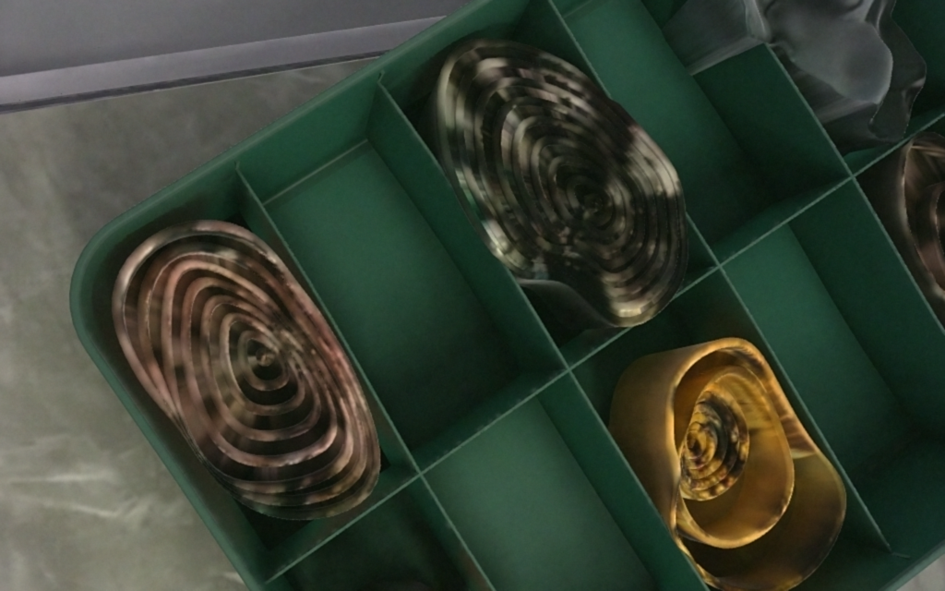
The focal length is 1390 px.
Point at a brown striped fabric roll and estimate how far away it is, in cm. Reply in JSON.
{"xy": [265, 416], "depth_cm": 44.4}
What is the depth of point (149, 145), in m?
0.496
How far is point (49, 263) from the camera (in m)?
0.486
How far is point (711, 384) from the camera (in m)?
0.456
